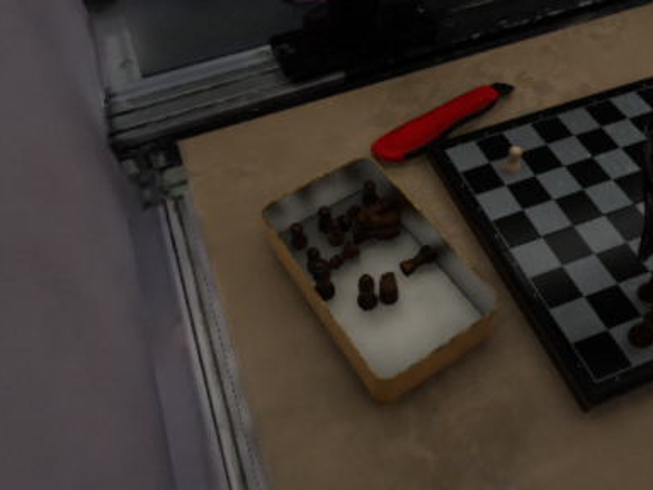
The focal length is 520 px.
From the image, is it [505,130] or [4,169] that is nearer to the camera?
[4,169]

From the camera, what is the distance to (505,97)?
57.9cm

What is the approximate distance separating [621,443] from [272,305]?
289mm

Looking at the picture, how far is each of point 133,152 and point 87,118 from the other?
0.071 meters

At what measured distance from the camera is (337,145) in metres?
0.561

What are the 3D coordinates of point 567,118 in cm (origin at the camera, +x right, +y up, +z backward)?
(24.9, 13.1, -52.8)

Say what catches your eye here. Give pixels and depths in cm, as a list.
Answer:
- red utility knife (454,116): 54.9 cm

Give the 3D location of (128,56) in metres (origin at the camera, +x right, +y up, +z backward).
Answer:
(-0.246, 0.234, -0.667)

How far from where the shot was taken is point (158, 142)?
604 mm

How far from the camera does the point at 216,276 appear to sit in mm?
481

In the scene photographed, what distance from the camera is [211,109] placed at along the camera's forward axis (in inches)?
23.76

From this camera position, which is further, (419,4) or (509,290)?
(419,4)

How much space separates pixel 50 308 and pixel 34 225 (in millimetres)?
54

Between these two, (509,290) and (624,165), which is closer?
(509,290)

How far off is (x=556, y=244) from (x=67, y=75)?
485 millimetres

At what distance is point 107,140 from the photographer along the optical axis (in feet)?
1.933

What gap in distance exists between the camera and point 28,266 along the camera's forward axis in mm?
292

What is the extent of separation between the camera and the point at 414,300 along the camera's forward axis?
0.443 metres
